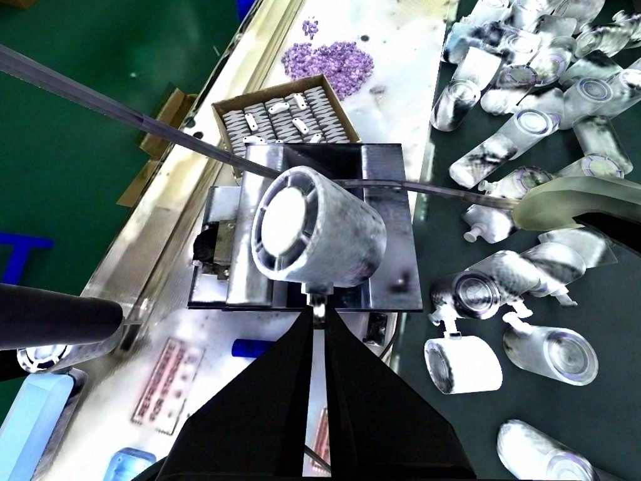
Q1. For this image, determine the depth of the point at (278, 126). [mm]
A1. Approximately 289 millimetres.

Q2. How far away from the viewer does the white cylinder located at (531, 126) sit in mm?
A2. Approximately 304 millimetres.

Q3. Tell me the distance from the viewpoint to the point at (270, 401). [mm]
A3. Approximately 44 millimetres.

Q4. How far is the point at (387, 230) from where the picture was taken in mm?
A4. Approximately 144 millimetres.

